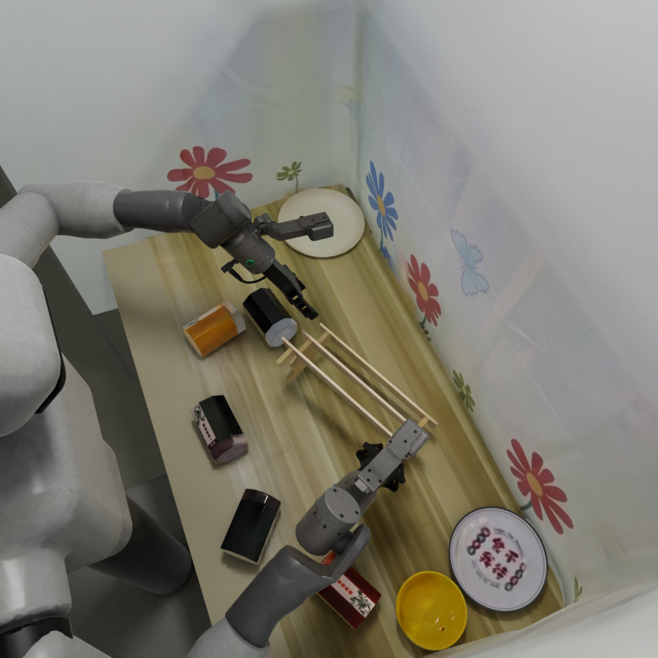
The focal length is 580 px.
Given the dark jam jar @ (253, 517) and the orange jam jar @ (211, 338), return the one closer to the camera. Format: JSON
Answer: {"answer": "dark jam jar"}
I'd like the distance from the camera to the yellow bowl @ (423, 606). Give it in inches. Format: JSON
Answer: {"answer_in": 40.6}
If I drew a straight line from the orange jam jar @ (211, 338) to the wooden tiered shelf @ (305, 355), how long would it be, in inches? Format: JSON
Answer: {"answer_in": 8.3}
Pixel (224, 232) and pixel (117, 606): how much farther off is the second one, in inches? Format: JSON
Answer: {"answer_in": 21.9}
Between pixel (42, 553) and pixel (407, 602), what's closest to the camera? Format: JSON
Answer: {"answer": "pixel (42, 553)"}
